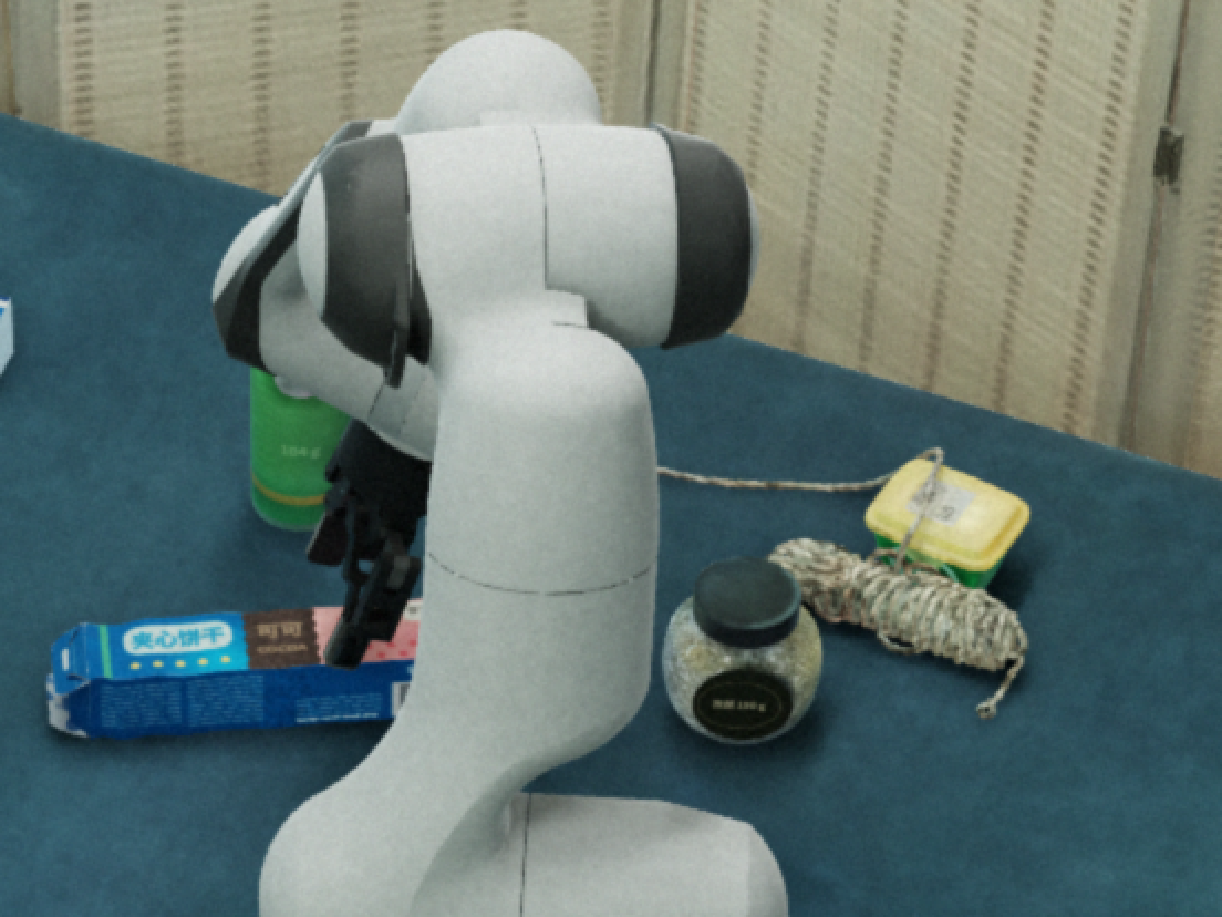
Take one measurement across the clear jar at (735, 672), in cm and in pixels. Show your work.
True size ~ 9.5 cm
Opposite edges: (662, 665), (818, 680)
Size in pixels = sqrt((818 - 662)**2 + (680 - 665)**2) = 157 px
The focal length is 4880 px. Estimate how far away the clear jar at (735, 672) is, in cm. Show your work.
Distance = focal length * true size / size in pixels = 4880 * 9.5 / 157 = 295.3 cm
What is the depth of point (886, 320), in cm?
355.6
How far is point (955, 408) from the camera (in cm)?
321.3
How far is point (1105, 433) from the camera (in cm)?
342.5
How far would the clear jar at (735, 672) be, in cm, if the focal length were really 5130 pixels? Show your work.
Distance = focal length * true size / size in pixels = 5130 * 9.5 / 157 = 310.4 cm
